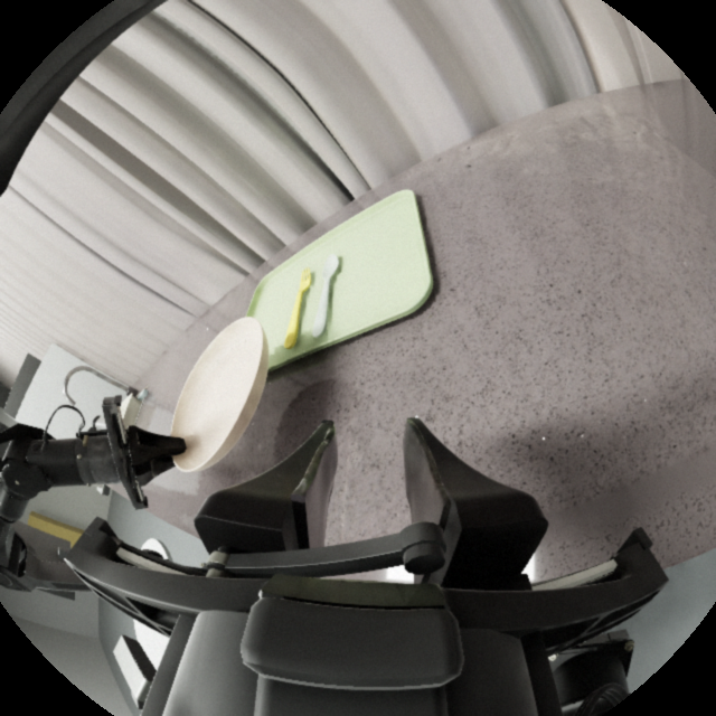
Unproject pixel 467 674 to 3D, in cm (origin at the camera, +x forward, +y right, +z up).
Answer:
(1.9, 1.3, -3.7)

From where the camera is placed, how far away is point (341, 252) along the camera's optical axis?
1.515 feet

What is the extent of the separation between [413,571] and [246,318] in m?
0.34

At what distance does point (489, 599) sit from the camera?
0.03 metres

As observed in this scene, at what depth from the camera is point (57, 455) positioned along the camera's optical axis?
19.5cm

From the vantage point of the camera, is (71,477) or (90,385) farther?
(90,385)

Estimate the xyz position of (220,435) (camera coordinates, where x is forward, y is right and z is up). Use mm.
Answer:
(293, -148, -84)

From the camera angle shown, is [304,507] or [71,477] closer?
[304,507]

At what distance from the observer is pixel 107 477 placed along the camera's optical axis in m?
0.23

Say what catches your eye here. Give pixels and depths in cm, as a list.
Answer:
- cream plate (201, 413): 35.0 cm
- yellow fork (291, 342): 40.5 cm
- spoon (327, 272): 44.8 cm

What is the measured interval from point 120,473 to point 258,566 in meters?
0.33

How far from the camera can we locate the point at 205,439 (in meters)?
0.31

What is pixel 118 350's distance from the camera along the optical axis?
3.654 feet

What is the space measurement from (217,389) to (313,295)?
20.0cm

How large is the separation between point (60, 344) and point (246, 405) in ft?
5.98

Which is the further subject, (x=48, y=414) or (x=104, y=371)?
(x=104, y=371)

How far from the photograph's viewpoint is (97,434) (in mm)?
246

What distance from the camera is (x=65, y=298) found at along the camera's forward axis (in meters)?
0.79
